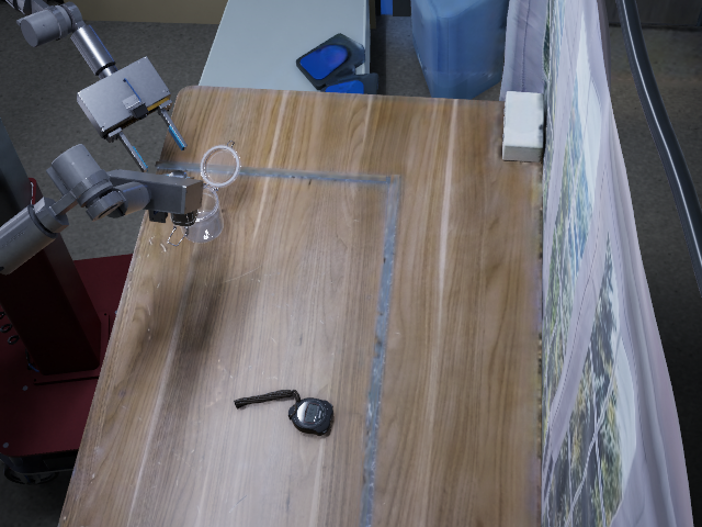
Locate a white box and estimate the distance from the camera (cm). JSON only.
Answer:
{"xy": [525, 124], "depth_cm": 201.0}

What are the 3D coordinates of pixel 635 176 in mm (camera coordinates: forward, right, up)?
(3096, 829, 254)

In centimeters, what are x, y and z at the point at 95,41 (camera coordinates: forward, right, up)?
(191.0, -45.8, 39.9)

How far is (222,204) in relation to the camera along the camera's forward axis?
1.995m

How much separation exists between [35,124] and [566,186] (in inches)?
91.13

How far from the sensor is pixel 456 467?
167.0 centimetres

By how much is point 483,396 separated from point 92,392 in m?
1.046

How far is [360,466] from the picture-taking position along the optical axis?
66.11 inches

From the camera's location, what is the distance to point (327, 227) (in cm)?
195.2

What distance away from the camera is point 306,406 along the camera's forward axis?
67.82 inches

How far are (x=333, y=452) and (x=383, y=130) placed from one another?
690 millimetres

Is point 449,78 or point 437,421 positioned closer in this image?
point 437,421

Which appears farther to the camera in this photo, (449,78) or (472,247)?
(449,78)

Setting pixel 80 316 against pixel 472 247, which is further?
pixel 80 316

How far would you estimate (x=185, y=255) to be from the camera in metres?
1.932

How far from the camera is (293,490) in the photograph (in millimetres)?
1662

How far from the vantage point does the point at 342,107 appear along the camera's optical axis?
2.123m

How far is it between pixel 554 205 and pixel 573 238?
0.250 meters

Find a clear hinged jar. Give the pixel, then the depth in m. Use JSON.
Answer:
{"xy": [219, 160], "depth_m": 1.947}
